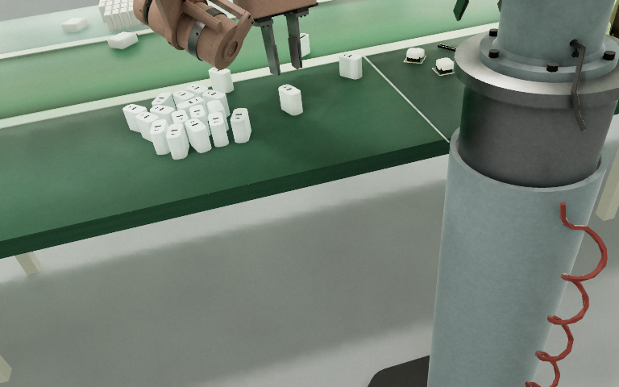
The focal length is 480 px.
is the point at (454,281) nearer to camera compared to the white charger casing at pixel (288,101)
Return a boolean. true
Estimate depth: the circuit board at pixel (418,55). about 97.3 centimetres
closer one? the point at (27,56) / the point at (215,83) the point at (215,83)
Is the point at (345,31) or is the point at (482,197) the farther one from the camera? the point at (345,31)
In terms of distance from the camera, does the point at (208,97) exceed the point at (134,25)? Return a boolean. false
